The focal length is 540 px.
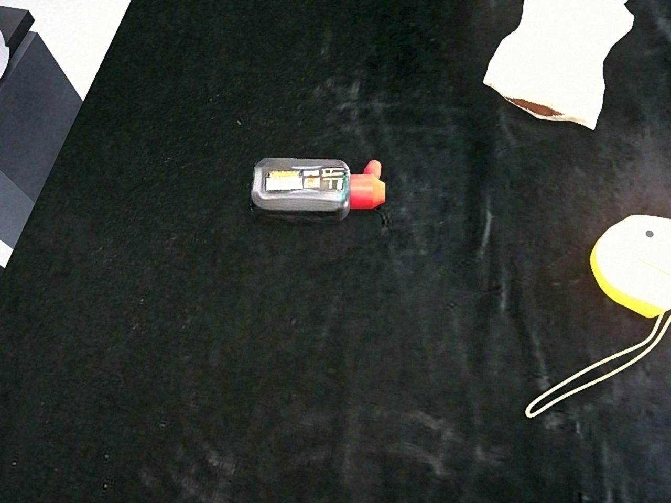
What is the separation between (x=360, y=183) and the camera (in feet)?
1.41

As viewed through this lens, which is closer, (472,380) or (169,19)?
(472,380)

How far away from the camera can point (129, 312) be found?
41.9cm

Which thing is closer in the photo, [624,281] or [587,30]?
[624,281]

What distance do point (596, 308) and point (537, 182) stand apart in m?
0.12

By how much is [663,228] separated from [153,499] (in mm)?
413

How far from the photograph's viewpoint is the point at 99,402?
0.39 m

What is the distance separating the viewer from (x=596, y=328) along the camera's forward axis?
40.4 cm

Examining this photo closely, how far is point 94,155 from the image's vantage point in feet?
1.59

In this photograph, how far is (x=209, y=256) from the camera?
1.436ft

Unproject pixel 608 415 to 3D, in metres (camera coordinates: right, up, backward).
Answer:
(0.191, -0.115, -0.377)

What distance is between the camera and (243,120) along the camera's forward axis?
1.628ft

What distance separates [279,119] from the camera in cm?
49.6

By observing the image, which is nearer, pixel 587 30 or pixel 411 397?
pixel 411 397

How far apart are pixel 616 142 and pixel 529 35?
12.7 cm

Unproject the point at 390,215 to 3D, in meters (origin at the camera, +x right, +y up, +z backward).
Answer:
(0.046, 0.030, -0.450)

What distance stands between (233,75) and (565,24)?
1.047ft
